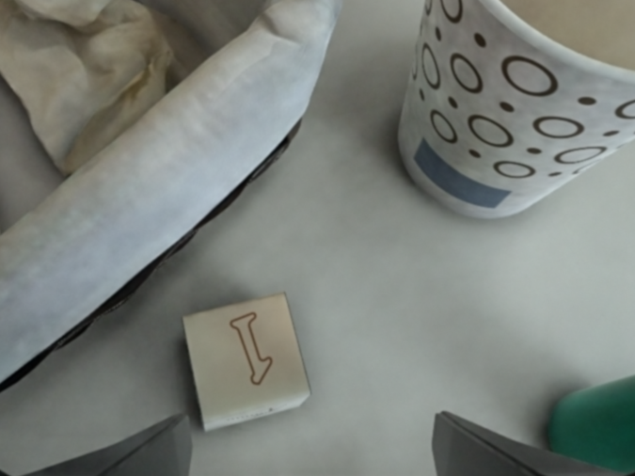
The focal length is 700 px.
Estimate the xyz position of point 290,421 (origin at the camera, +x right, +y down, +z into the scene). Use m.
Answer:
(-0.009, 0.056, 0.225)

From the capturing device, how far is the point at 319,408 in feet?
0.746

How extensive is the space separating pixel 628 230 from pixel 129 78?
18.4 centimetres

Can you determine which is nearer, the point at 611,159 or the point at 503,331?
the point at 503,331

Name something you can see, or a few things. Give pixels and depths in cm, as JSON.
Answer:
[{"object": "patterned paper cup", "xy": [553, 61], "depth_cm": 14.9}, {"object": "cube", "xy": [227, 359], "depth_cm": 19.8}]

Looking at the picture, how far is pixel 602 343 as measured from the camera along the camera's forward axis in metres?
0.244

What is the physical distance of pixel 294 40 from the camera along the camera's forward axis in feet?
0.546

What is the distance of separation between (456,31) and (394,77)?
0.103 meters

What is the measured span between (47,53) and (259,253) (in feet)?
0.313

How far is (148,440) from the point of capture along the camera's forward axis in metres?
0.127

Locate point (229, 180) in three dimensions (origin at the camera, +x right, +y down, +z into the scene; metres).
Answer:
(-0.024, -0.016, 0.190)

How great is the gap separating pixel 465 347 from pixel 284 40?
125 millimetres

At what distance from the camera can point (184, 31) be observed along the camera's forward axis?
23.2 centimetres

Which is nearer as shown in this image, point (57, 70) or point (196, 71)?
point (196, 71)

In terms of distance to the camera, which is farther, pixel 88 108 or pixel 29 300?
pixel 88 108

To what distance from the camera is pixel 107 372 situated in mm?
224

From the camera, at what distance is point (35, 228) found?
0.146 meters

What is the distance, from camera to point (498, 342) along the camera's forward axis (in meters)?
0.241
